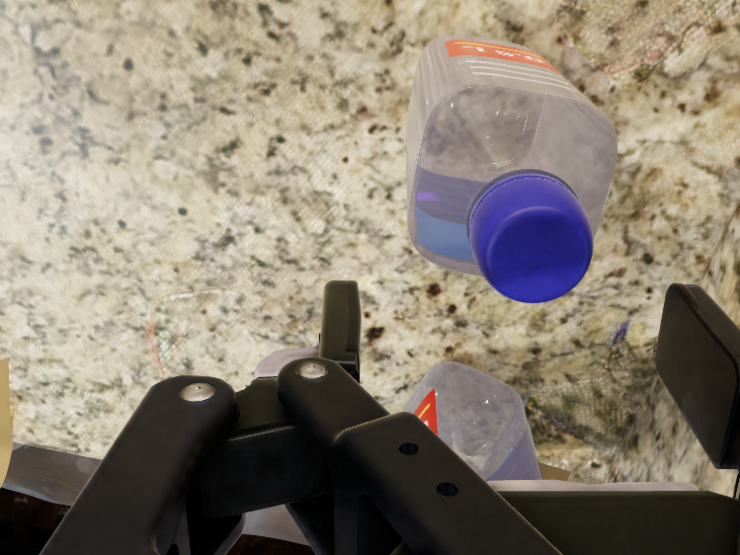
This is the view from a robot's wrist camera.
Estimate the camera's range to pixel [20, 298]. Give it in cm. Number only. 40.0
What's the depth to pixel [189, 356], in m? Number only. 0.411
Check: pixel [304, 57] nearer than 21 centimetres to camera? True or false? False.
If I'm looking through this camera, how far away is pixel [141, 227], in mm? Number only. 379
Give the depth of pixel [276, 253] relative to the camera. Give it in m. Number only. 0.382
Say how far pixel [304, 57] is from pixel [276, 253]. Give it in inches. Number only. 4.0
